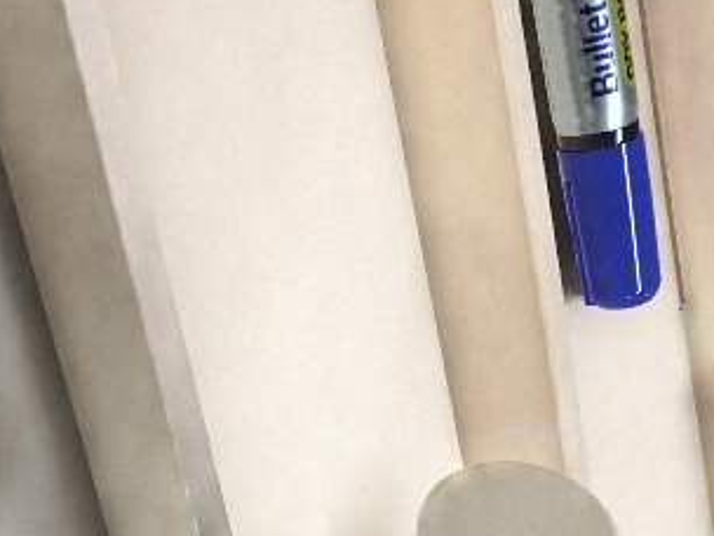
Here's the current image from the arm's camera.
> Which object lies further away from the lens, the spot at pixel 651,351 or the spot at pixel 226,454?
The spot at pixel 651,351 is further.
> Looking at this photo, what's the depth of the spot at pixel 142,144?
Roughly 21.9 cm from the viewpoint.
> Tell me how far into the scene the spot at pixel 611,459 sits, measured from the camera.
32.3 cm.
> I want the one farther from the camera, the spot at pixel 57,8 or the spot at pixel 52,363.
Farther: the spot at pixel 52,363
